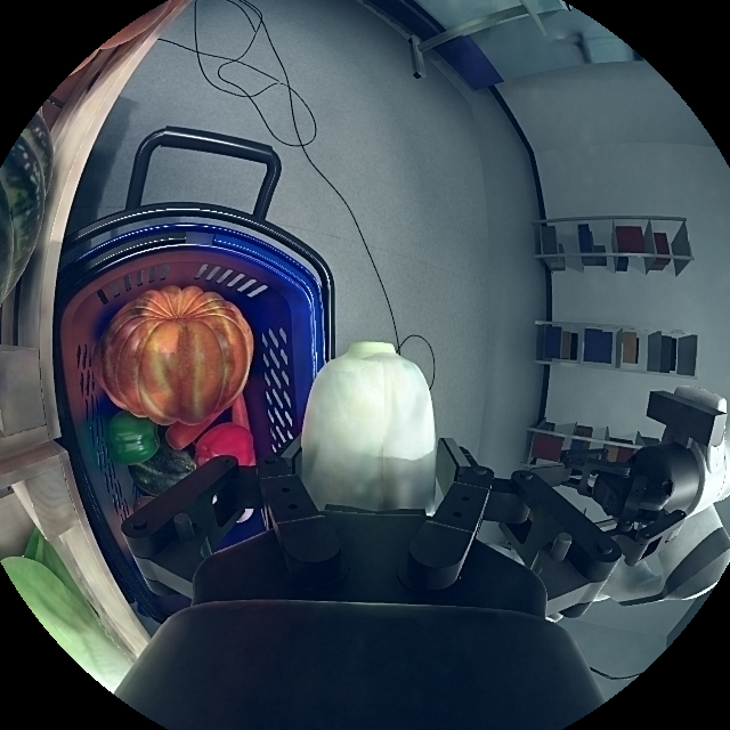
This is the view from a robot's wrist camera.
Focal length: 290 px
**Question:** How far from the tips of my gripper is the orange pumpkin @ (x=160, y=373)? I need it in cm. Just the number.
**Answer:** 22.3

